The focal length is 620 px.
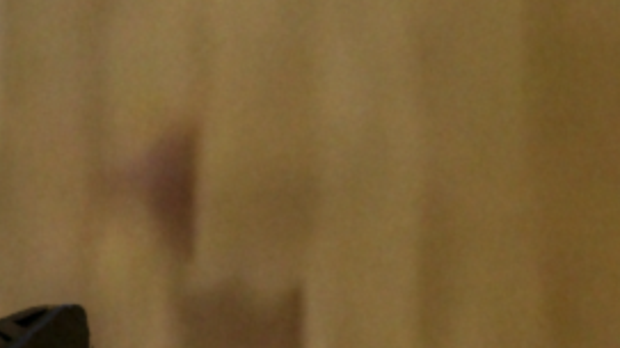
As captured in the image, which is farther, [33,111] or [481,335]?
[33,111]

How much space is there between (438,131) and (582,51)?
0.086 feet

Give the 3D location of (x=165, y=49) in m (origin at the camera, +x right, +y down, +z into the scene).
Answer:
(-0.027, -0.024, 0.121)

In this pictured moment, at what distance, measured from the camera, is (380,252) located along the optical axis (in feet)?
0.346

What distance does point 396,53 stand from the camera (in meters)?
0.105

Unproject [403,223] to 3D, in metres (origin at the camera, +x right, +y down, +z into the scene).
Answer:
(0.016, 0.008, 0.104)

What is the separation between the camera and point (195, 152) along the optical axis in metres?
0.119

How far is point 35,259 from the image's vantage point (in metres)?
0.131

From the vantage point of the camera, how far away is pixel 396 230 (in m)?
0.104

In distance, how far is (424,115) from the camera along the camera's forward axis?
0.103 metres

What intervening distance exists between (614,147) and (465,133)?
0.023m

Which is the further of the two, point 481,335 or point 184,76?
point 184,76

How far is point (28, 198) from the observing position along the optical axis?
0.434 ft

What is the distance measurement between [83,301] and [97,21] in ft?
0.179

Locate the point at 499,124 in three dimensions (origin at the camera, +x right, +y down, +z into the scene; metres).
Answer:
(0.031, -0.008, 0.098)

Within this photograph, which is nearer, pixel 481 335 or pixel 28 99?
pixel 481 335

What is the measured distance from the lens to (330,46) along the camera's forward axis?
0.109 m

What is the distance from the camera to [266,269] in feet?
0.371

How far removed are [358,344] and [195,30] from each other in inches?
2.54
